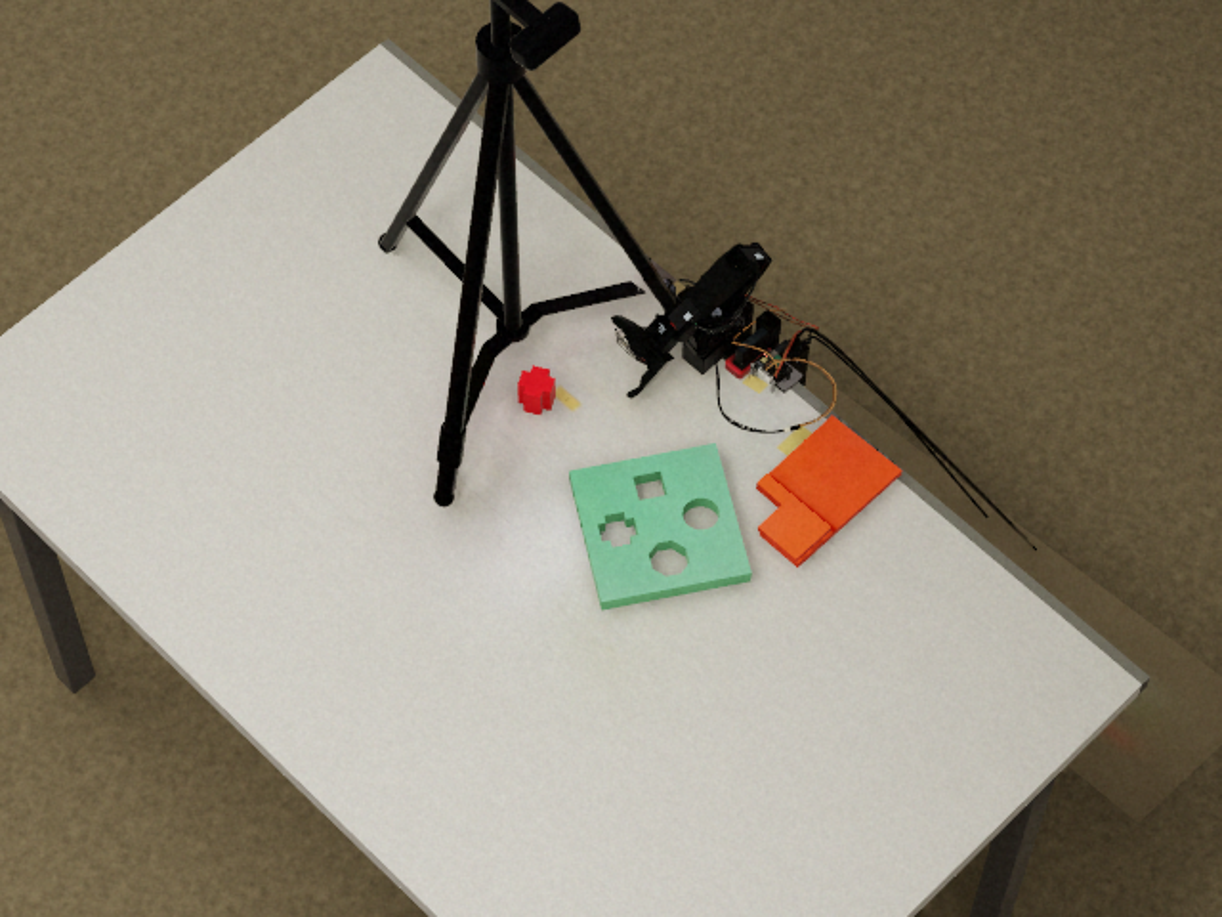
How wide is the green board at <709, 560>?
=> Around 0.17 m.
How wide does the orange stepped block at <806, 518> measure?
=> Around 0.11 m.
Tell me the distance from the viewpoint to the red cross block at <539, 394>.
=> Around 3.55 m.
